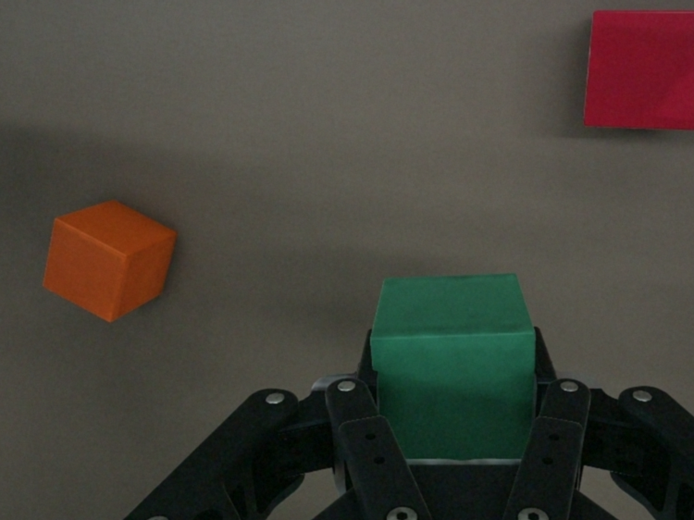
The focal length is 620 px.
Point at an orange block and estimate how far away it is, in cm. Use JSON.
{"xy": [130, 263], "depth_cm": 36.5}
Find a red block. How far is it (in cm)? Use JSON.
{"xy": [634, 47], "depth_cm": 26.2}
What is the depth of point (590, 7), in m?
0.305
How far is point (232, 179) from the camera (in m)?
0.381
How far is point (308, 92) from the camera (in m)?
0.352
